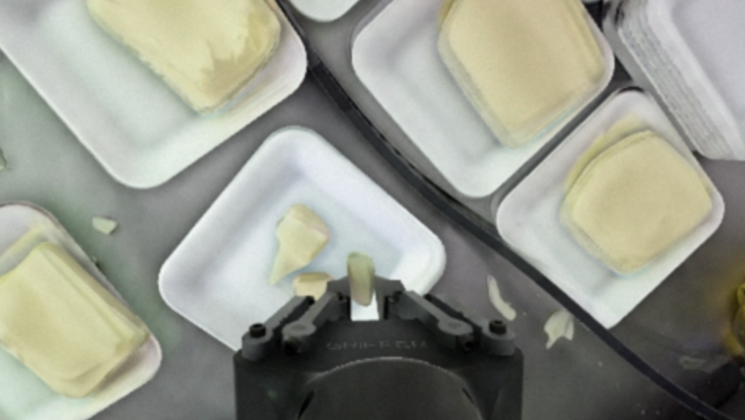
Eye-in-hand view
Distance, please: fingertips to the black power cord seen at 378,142.
9.1 cm

